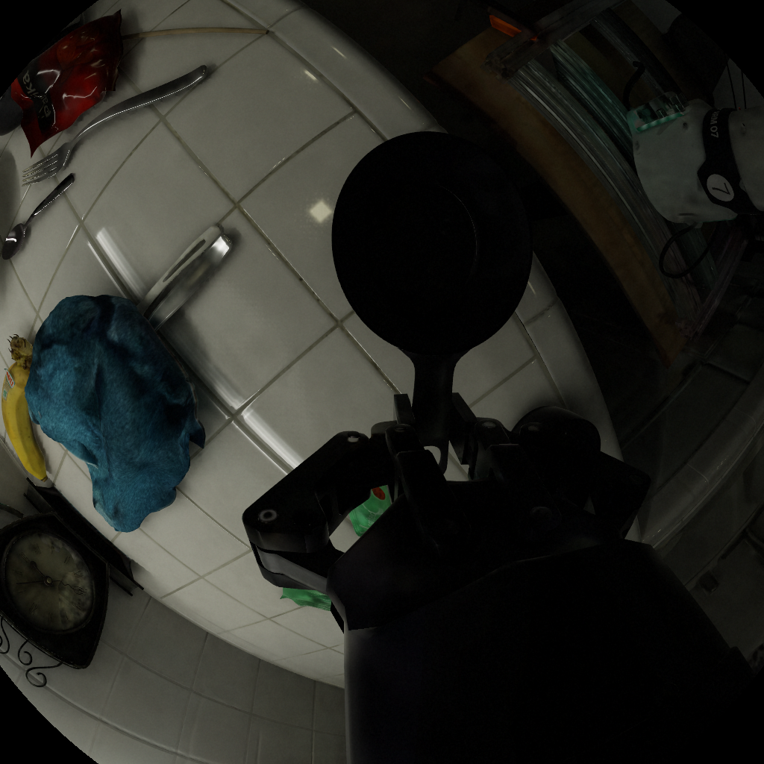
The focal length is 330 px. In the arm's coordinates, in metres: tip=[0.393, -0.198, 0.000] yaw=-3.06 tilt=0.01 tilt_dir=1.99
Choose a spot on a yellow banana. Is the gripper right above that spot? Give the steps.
Yellow banana: at (14, 383)
Spot straight below the gripper: (409, 372)
Error right in the image ≈ -0.406 m
Error up in the image ≈ 0.009 m (as if seen from straight overhead; perspective puts the point's pixel below the landing spot)
Image right, in the arm's axes = (cos(yaw), sin(yaw)) = (cos(-3.06), sin(-3.06)) = (-0.997, -0.082)
Image up, in the arm's axes = (-sin(yaw), cos(yaw)) = (0.082, -0.997)
Move = error right × image right + error up × image up = -0.406 × (-0.997, -0.082) + 0.009 × (0.082, -0.997) = (0.406, 0.024) m
New position = tip + move = (0.393, -0.198) + (0.406, 0.024) = (0.799, -0.174) m
Length of the move = √(0.406² + 0.024²) = 0.407 m
Lined up (within 0.02 m)? 0.407 ≥ 0.02, so no
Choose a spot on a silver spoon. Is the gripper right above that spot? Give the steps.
Silver spoon: at (70, 178)
Spot straight below the gripper: (409, 372)
Error right in the image ≈ -0.293 m
Error up in the image ≈ 0.188 m
Image right, in the arm's axes = (cos(yaw), sin(yaw)) = (cos(-3.06), sin(-3.06)) = (-0.997, -0.082)
Image up, in the arm's axes = (-sin(yaw), cos(yaw)) = (0.082, -0.997)
Move = error right × image right + error up × image up = -0.293 × (-0.997, -0.082) + 0.188 × (0.082, -0.997) = (0.308, -0.163) m
New position = tip + move = (0.393, -0.198) + (0.308, -0.163) = (0.701, -0.361) m
Length of the move = √(0.308² + (-0.163)²) = 0.348 m
Lined up (within 0.02 m)? 0.348 ≥ 0.02, so no
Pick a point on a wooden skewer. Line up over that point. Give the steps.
Wooden skewer: at (266, 31)
Spot straight below the gripper: (409, 372)
Error right in the image ≈ -0.105 m
Error up in the image ≈ 0.272 m
Image right, in the arm's axes = (cos(yaw), sin(yaw)) = (cos(-3.06), sin(-3.06)) = (-0.997, -0.082)
Image up, in the arm's axes = (-sin(yaw), cos(yaw)) = (0.082, -0.997)
Move = error right × image right + error up × image up = -0.105 × (-0.997, -0.082) + 0.272 × (0.082, -0.997) = (0.127, -0.263) m
New position = tip + move = (0.393, -0.198) + (0.127, -0.263) = (0.520, -0.461) m
Length of the move = √(0.127² + (-0.263)²) = 0.292 m
Lined up already (within 0.02 m)? 0.292 ≥ 0.02, so no
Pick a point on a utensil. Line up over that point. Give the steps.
Utensil: at (172, 298)
Spot straight below the gripper: (409, 372)
Error right in the image ≈ -0.167 m
Error up in the image ≈ 0.063 m
Image right, in the arm's axes = (cos(yaw), sin(yaw)) = (cos(-3.06), sin(-3.06)) = (-0.997, -0.082)
Image up, in the arm's axes = (-sin(yaw), cos(yaw)) = (0.082, -0.997)
Move = error right × image right + error up × image up = -0.167 × (-0.997, -0.082) + 0.063 × (0.082, -0.997) = (0.172, -0.049) m
New position = tip + move = (0.393, -0.198) + (0.172, -0.049) = (0.565, -0.247) m
Length of the move = √(0.172² + (-0.049)²) = 0.179 m
Lined up already (within 0.02 m)? 0.179 ≥ 0.02, so no
